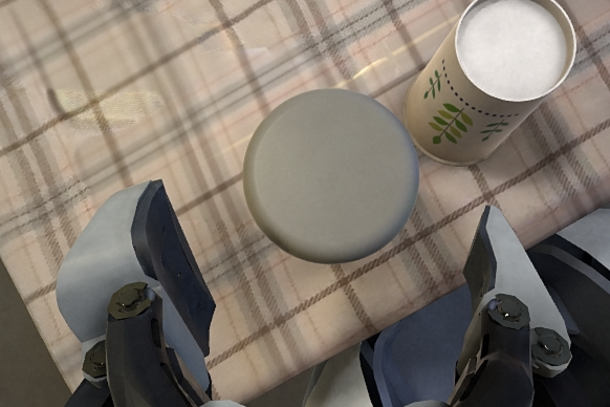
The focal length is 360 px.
The paper cup at (520, 37): left or right of the hand?

right

By how much, and which way, is the cup at (320, 153) off to the side of the gripper? (Unit: cm)

0.5 to the left

Tell me whether the surface at (395, 49) is left or right of the end effector.

right

